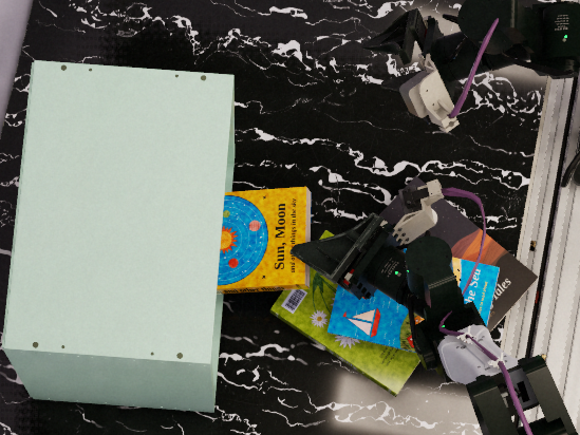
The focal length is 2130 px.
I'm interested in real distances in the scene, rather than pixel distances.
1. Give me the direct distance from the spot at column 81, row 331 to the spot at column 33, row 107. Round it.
0.3 m
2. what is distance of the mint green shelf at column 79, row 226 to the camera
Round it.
2.5 m
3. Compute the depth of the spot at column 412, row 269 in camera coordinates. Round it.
2.5 m
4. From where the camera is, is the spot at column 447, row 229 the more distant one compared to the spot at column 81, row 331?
Yes
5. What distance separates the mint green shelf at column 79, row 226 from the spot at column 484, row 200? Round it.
0.6 m
